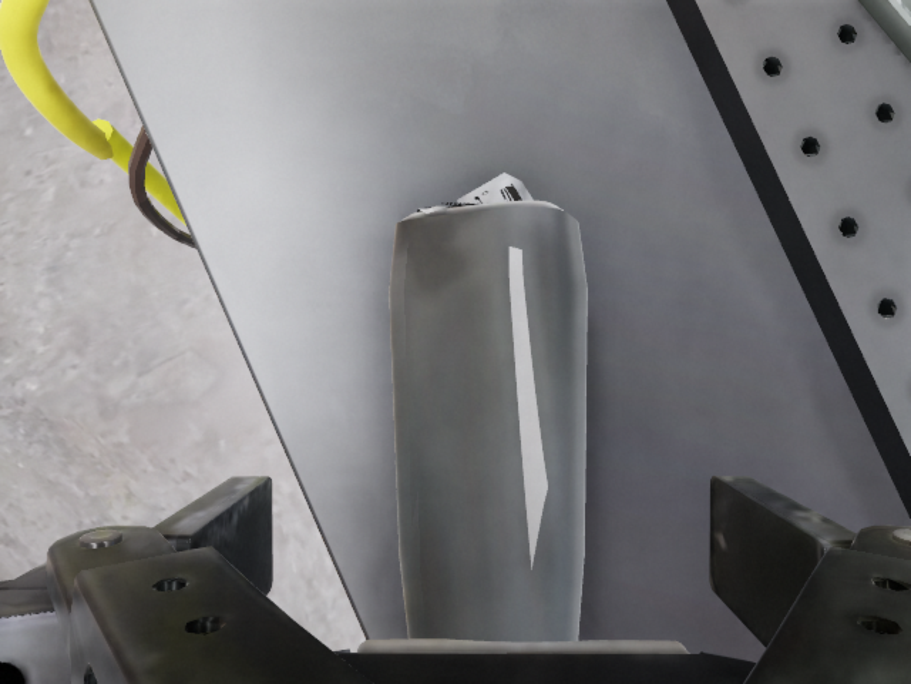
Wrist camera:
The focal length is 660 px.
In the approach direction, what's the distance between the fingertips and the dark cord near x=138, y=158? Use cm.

Approximately 11.5 cm.

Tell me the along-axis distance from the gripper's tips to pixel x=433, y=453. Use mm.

18 mm in the pointing direction.

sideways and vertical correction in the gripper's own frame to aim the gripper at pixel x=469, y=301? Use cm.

To center pixel x=469, y=301 on the tool axis, the gripper moves 0.3 cm to the left and 4.3 cm up.

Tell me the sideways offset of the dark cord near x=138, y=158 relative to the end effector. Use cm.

Roughly 12.4 cm to the left for the dark cord near x=138, y=158.

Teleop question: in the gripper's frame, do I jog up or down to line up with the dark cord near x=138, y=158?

For pointing at the dark cord near x=138, y=158, the required vertical shift in gripper coordinates is up.

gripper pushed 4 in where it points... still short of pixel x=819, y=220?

No.

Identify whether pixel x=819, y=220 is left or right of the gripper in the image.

Right, I think.

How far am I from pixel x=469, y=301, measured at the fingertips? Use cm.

Estimated at 4.6 cm.

